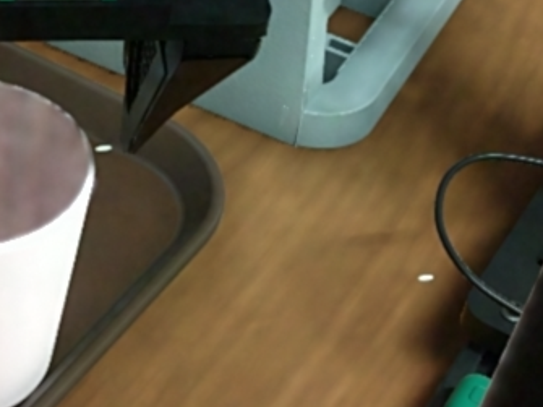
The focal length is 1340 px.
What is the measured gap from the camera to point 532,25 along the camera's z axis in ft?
2.088

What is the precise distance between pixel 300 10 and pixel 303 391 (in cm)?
14.6

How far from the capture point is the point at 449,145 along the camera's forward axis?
0.558 metres

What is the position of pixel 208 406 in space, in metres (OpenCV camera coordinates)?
(-0.021, 0.066, 0.436)

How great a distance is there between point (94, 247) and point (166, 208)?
0.035 meters

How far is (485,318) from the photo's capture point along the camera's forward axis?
1.436 ft

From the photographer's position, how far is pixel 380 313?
479 mm

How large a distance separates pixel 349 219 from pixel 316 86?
2.29 inches

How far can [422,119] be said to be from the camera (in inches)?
22.38

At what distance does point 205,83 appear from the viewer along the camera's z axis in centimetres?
33.4

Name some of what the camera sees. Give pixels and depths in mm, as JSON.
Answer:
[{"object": "pink cup", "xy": [5, 200], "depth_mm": 422}]

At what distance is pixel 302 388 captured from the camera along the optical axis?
0.448 meters

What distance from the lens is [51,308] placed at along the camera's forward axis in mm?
389

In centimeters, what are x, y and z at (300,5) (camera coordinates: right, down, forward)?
(1.1, -7.4, 50.2)
